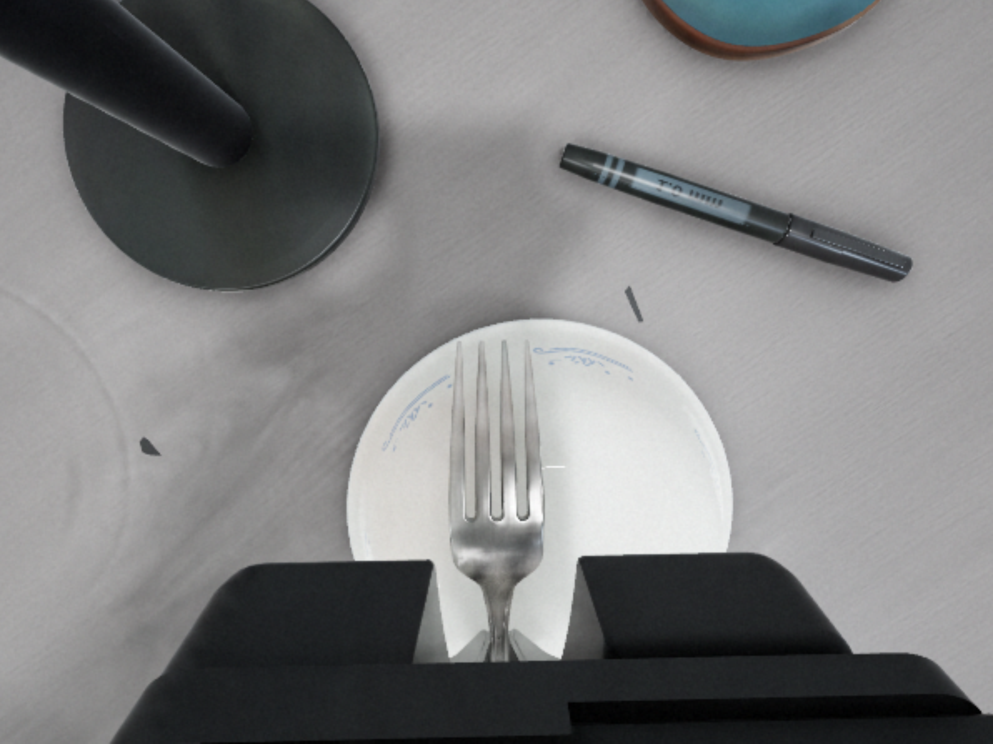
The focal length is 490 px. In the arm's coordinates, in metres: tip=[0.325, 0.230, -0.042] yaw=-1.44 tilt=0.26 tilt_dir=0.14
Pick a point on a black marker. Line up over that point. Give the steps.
Black marker: pixel (753, 213)
Going straight down, the gripper lands at: (497, 615)
Offset right in the image ≈ 0.099 m
Offset up in the image ≈ 0.129 m
Image right, in the arm's axes = (cos(yaw), sin(yaw)) = (cos(-1.44), sin(-1.44)) = (0.130, -0.991)
Image up, in the arm's axes = (-sin(yaw), cos(yaw)) = (0.991, 0.130)
Move = offset right × image right + offset up × image up = 0.099 × (0.130, -0.991) + 0.129 × (0.991, 0.130) = (0.141, -0.081) m
Target = tip + move = (0.325, 0.230) + (0.141, -0.081) = (0.466, 0.149) m
Distance to move = √(0.141² + (-0.081)²) = 0.163 m
Lined up to begin with (within 0.02 m)? 0.163 ≥ 0.02, so no
